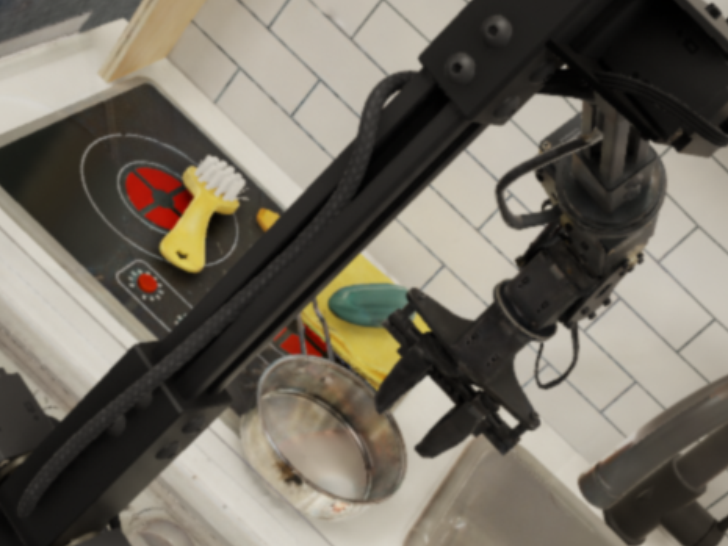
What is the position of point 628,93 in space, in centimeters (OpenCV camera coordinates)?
(7.1, -4.8, 33.8)

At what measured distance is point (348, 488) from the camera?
0.72m

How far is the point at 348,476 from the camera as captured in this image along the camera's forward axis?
0.72m

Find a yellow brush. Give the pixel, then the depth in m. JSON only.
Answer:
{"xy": [205, 186], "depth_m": 0.797}

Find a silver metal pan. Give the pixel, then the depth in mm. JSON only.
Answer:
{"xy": [323, 421], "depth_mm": 743}

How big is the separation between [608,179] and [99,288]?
0.32 meters

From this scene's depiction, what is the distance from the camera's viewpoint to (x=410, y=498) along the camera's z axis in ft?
2.48

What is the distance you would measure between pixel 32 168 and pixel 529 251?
297 millimetres

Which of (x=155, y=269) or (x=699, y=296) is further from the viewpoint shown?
(x=699, y=296)

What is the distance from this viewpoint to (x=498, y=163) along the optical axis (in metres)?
0.83

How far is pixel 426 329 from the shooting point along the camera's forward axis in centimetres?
85.9

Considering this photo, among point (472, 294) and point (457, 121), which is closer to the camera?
point (457, 121)

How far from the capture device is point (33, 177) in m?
0.74

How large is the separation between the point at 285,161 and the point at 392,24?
5.20 inches

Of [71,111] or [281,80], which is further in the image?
[281,80]

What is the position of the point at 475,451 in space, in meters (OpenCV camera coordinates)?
(0.072, 0.115, 0.814)

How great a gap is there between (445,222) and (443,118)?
1.699ft

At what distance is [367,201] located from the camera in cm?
36.3

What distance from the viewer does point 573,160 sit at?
52.6 centimetres
